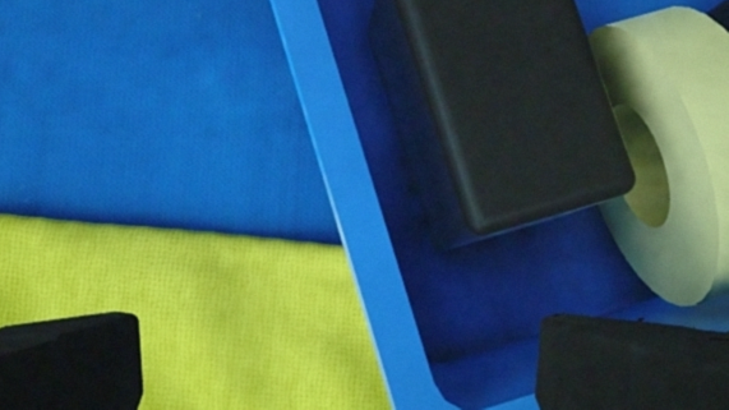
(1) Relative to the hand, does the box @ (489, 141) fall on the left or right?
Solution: right
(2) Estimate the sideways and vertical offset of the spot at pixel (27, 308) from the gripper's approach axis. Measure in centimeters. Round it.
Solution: 10 centimeters left / 9 centimeters down
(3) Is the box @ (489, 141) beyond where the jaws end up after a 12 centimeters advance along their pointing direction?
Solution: no
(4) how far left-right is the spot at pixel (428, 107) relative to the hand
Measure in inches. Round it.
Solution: 1 inch right
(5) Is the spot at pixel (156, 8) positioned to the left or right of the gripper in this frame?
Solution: left
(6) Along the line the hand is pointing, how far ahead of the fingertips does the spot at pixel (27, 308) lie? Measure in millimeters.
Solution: 182 millimeters
